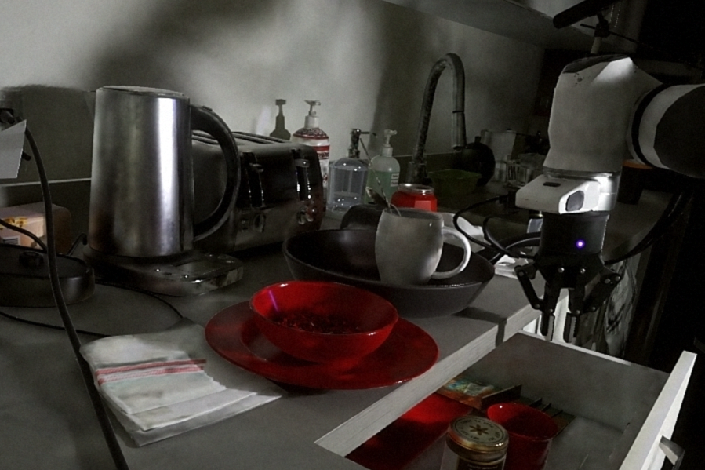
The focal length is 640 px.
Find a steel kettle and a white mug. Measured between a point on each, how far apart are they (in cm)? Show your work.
Steel kettle: pixel (131, 202), depth ~ 88.6 cm
White mug: pixel (416, 238), depth ~ 91.4 cm
Offset in the image plane ~ 40.3 cm
Depth offset = 91.4 - 88.6 = 2.8 cm
Straight-line distance = sqrt(offset in the image plane**2 + depth offset**2) = sqrt(40.3**2 + 2.8**2) = 40.4 cm
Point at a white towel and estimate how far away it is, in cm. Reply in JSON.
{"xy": [201, 384], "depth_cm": 60.7}
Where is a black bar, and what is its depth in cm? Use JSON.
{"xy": [601, 4], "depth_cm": 126.4}
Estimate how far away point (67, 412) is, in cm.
55.7
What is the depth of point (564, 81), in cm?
75.1
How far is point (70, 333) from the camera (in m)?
0.656
